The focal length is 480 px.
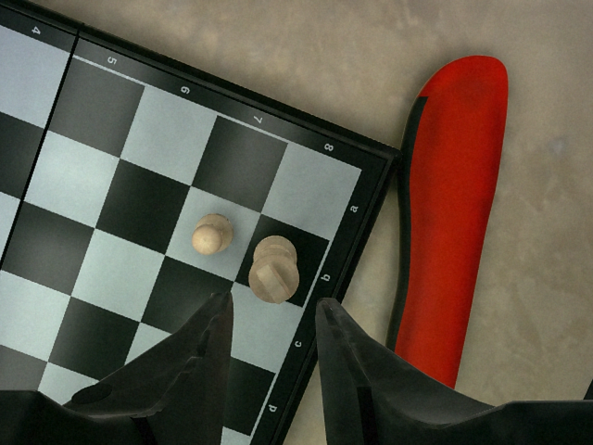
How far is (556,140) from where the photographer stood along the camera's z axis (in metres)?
0.22

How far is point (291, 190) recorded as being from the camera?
7.93 inches

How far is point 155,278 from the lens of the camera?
203mm

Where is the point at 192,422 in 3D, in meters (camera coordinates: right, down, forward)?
(-0.019, 0.036, 0.087)

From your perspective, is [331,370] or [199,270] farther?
[199,270]

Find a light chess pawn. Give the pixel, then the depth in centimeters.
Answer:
(218, 235), 17.6 centimeters

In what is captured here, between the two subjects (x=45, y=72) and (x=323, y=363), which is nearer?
(x=323, y=363)

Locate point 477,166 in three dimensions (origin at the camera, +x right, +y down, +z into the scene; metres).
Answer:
(0.077, -0.024, 0.206)

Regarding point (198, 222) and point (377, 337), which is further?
point (377, 337)

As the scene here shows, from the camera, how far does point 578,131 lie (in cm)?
22.0

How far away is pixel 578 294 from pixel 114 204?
0.21 metres

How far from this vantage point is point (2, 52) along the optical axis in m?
0.19

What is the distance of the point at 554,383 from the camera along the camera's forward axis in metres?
0.23

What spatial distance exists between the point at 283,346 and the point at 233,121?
0.10 m

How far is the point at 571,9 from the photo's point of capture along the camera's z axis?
0.703 ft

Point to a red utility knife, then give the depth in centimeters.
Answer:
[429, 250], 20.9 centimeters

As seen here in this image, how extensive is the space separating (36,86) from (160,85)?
0.167ft

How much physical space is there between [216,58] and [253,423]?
0.533 feet

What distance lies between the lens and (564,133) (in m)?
0.22
